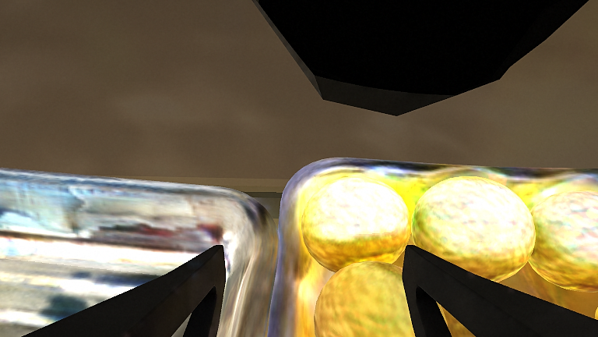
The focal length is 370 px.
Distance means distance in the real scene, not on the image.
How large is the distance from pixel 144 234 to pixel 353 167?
0.127m

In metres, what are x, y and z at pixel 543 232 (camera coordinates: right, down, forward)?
(0.121, 0.031, 0.182)

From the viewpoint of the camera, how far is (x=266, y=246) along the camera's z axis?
0.178 metres

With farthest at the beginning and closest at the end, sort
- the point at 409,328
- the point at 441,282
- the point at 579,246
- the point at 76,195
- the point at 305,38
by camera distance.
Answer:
the point at 76,195 > the point at 579,246 > the point at 409,328 > the point at 441,282 > the point at 305,38

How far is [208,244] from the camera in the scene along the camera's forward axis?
8.14 inches

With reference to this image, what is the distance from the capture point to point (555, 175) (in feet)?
0.692

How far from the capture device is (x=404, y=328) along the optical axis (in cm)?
13.6

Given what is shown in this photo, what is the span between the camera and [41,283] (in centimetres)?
20.6

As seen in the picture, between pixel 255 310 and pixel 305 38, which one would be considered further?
pixel 255 310

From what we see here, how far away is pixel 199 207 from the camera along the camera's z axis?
20.0 cm

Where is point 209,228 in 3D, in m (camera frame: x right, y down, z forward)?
(-0.049, 0.033, 0.204)

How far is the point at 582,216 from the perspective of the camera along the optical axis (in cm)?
17.3

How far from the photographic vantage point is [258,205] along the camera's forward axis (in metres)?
0.195

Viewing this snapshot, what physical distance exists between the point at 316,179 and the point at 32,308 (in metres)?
0.169

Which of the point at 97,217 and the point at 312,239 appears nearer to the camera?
the point at 312,239

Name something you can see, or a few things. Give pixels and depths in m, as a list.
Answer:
- round yellow food (380, 216): 0.175 m

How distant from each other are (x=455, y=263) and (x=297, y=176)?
95 mm

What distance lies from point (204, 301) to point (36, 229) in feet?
0.527
